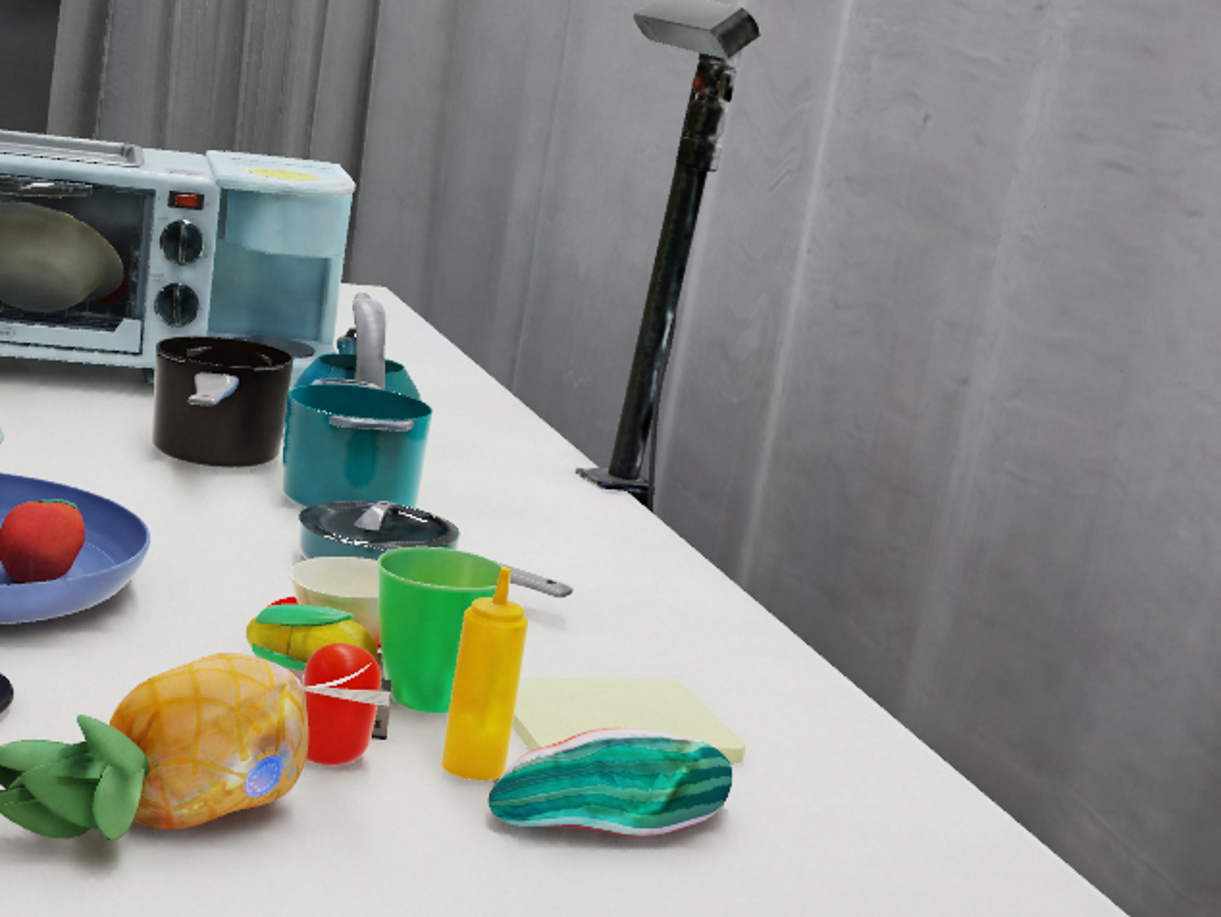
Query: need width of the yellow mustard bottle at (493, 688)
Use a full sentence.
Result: For the yellow mustard bottle at (493, 688), the width is 34 millimeters.
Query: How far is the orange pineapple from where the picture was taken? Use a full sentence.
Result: From where the picture was taken, the orange pineapple is about 938 millimeters away.
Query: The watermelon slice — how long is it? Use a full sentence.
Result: Tip to tip, the watermelon slice measures about 128 millimeters.
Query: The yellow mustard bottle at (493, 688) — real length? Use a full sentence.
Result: The longest side of the yellow mustard bottle at (493, 688) is approximately 117 millimeters.
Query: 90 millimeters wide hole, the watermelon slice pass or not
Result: yes
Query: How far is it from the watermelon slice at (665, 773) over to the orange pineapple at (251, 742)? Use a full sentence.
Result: The straight-line distance between the watermelon slice at (665, 773) and the orange pineapple at (251, 742) is 213 millimeters.
